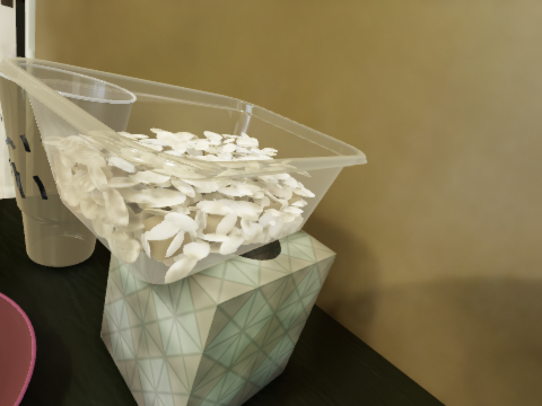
How far do you reckon the clear plastic box @ (165, 224) is from the spot at pixel (340, 212)? (in m) Reply in plain English.
=> Taking depth into account, the clear plastic box @ (165, 224) and the spot at pixel (340, 212) are 0.258 m apart.
For this image, is the spot at pixel (519, 384) less than 0.5 m away from the camera?
=> Yes.
Camera-to-clear plastic box @ (165, 224) range? (in m) Reply in plain English.
=> From the viewpoint of this photo, the clear plastic box @ (165, 224) is 0.120 m away.
Find which of the spot at pixel (14, 7) and the spot at pixel (271, 23) lies farther from the camera. Reply in plain English.
=> Comparing how far the spot at pixel (14, 7) and the spot at pixel (271, 23) are from the camera, the farther is the spot at pixel (14, 7).
In the actual world, the spot at pixel (271, 23) is how far from the spot at pixel (507, 282)? (in m) Reply in plain English.
=> Between the spot at pixel (271, 23) and the spot at pixel (507, 282), the distance is 0.370 m.
